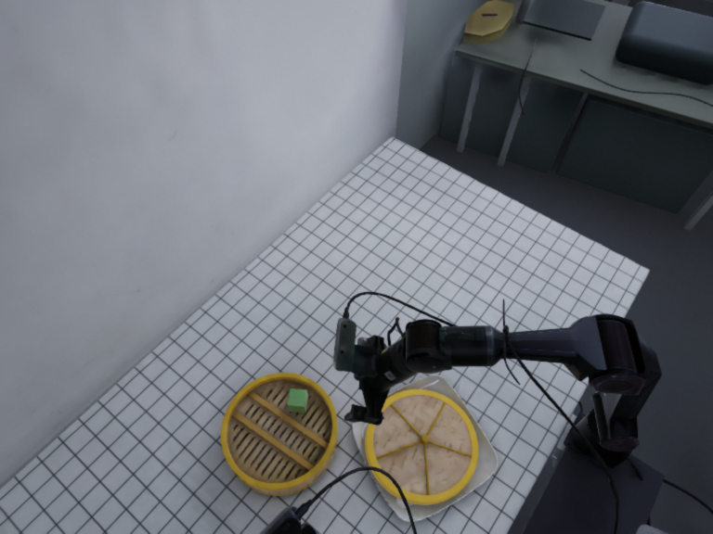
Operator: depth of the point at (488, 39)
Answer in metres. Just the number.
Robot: 2.18
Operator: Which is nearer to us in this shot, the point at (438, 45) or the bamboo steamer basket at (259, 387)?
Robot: bamboo steamer basket at (259, 387)
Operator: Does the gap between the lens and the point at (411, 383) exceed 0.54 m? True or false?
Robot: true
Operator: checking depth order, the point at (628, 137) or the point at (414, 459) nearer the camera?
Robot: point at (414, 459)
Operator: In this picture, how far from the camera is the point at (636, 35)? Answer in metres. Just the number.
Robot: 2.01
